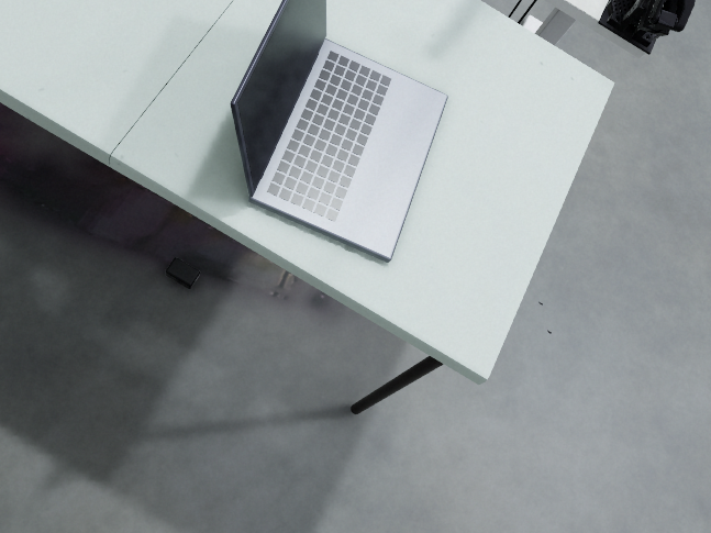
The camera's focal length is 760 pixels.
Distance of the spot at pixel <513, 293> from the lens? Answer: 1.13 metres
How distant is the laptop seen at <360, 175> from the spot at pixel <513, 293>? Answer: 0.29 metres
What distance is the laptop seen at <360, 175> from the camera at? Answer: 1.11 metres
Relative to the camera, is the spot at pixel <47, 279> nearer than the spot at pixel <663, 125>? Answer yes or no. Answer: Yes
I'm trying to figure out if the spot at pixel <223, 406> or the spot at pixel <671, 301> is closer to the camera. Which? Answer: The spot at pixel <223, 406>
Report the depth value at the spot at pixel <707, 504>. Answer: 1.93 metres
